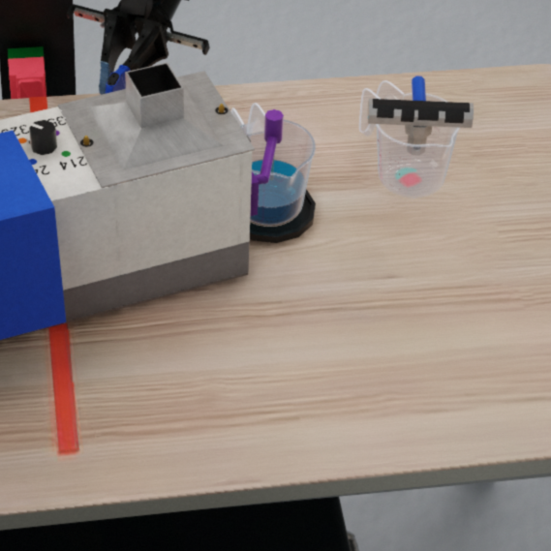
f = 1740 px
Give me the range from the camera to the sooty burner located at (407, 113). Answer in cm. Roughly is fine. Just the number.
186
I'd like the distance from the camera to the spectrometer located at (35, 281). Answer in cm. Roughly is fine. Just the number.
157
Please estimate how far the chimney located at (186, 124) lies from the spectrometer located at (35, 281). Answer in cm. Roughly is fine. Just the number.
24
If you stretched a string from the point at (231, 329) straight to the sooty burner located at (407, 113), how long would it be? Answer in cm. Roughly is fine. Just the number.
31
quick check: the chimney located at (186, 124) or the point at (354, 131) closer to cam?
chimney located at (186, 124)
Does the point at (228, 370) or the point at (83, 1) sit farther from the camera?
point at (83, 1)
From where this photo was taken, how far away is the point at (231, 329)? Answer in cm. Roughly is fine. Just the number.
177
